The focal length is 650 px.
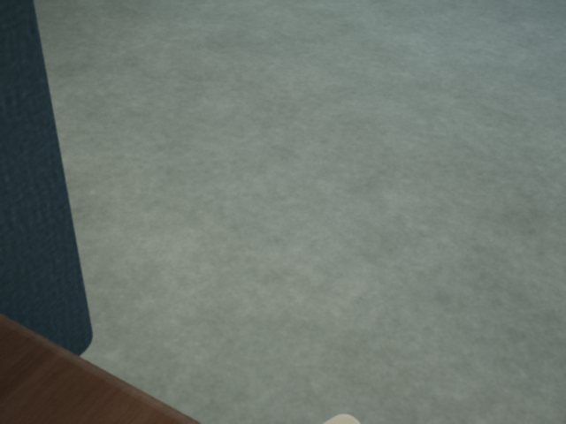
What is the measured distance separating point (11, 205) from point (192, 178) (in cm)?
130.1

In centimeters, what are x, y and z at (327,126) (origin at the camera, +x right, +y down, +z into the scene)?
(13.3, -25.5, 195.0)

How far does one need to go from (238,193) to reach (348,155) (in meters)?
0.36

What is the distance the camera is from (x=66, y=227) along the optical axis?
0.45 m

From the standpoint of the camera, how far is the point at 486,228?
62.38 inches

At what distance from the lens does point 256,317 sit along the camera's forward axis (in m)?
1.31

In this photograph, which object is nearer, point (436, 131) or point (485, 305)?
point (485, 305)

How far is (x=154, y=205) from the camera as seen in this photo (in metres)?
1.59

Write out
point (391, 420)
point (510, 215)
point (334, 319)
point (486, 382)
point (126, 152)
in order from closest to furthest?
1. point (391, 420)
2. point (486, 382)
3. point (334, 319)
4. point (510, 215)
5. point (126, 152)

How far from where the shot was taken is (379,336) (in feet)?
4.21

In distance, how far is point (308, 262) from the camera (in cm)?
144.9

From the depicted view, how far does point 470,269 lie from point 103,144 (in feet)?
3.37

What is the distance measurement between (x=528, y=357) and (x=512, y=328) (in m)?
0.08

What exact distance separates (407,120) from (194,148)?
666 millimetres

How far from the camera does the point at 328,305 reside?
1.34m

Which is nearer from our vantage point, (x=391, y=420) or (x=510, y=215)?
(x=391, y=420)

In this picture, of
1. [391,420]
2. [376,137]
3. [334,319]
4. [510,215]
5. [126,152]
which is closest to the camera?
[391,420]

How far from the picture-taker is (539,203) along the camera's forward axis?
1.68 meters

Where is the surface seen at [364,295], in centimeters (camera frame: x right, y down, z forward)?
(17.2, 17.6, 137.4)

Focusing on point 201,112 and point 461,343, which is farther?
point 201,112

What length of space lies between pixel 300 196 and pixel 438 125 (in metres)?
0.59

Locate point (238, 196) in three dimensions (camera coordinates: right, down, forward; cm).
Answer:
(-11.2, -3.9, 163.9)

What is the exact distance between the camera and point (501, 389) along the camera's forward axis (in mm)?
1192
